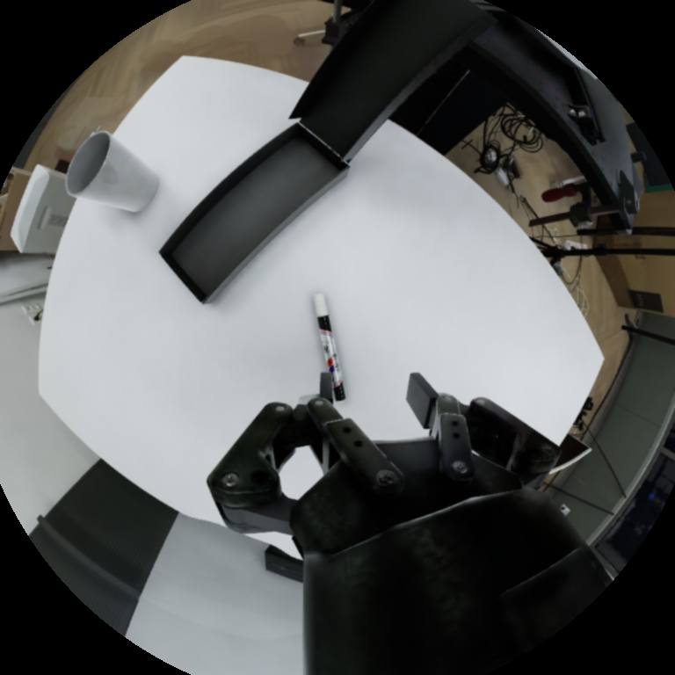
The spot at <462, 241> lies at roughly 31.6 centimetres from the camera.
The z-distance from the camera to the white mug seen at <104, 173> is 14.5 centimetres.
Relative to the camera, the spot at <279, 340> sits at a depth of 31.9 centimetres.
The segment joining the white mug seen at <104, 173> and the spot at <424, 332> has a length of 44.9 centimetres.
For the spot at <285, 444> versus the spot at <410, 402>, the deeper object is the spot at <410, 402>.
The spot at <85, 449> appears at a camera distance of 47.0 centimetres.
